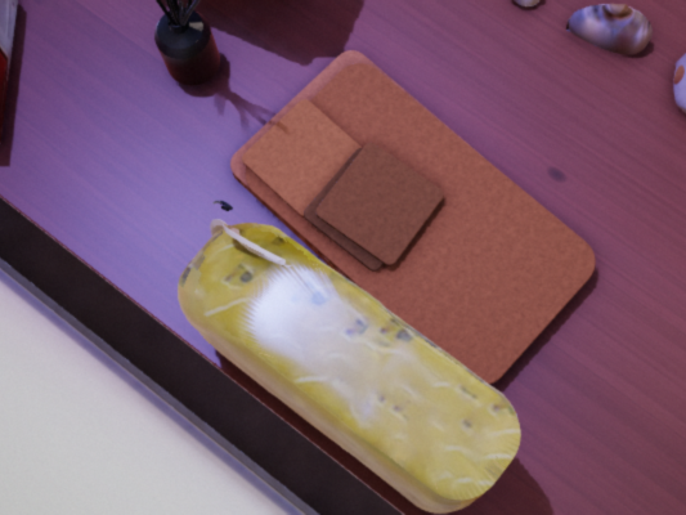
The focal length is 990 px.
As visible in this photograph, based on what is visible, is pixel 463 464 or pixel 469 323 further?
pixel 469 323

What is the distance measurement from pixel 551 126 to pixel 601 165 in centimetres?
7.3

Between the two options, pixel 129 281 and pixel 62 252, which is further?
pixel 62 252

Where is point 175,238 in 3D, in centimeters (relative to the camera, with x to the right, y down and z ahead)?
(-19.0, -2.1, 112.3)

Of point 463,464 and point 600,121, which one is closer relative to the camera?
point 463,464

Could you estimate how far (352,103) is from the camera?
113.3 centimetres

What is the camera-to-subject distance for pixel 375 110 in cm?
113.0

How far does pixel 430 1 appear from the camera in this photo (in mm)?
1197

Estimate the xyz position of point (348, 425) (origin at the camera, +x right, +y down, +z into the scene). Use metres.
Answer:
(0.004, 0.142, 0.833)

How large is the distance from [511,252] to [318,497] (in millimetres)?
842

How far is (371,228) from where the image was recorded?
1073 millimetres

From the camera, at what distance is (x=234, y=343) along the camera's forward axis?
868mm

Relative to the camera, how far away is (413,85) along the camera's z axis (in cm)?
116.5

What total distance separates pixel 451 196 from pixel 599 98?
22.2cm

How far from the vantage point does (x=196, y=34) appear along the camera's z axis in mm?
1104

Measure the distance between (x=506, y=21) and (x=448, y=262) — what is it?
32.0 centimetres

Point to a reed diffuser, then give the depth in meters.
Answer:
[197, 46], 1.107 meters

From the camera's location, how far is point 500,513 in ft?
3.35
